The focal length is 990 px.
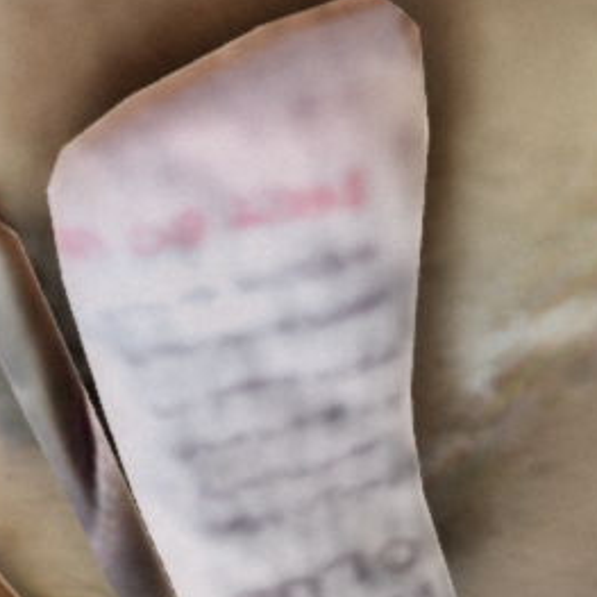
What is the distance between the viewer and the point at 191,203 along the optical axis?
0.444ft

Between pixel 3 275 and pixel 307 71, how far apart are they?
0.06m

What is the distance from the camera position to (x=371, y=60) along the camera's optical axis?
124mm

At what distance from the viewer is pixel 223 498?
0.15 metres

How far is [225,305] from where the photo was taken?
0.14 metres

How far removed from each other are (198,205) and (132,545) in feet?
0.27

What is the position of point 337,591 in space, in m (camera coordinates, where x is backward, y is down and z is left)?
(-0.168, 0.050, -0.006)

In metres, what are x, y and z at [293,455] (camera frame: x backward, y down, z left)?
(-0.153, 0.024, 0.001)

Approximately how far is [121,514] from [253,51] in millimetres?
97

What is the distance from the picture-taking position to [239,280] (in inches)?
5.45

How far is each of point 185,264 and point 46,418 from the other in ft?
0.16

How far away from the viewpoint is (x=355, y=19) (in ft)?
0.40

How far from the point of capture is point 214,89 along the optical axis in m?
0.13

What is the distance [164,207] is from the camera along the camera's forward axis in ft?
0.44

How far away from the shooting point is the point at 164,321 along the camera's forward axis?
0.14 meters

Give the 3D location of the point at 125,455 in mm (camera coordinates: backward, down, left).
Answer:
(-159, 25, 28)

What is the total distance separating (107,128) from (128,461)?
5.5 centimetres
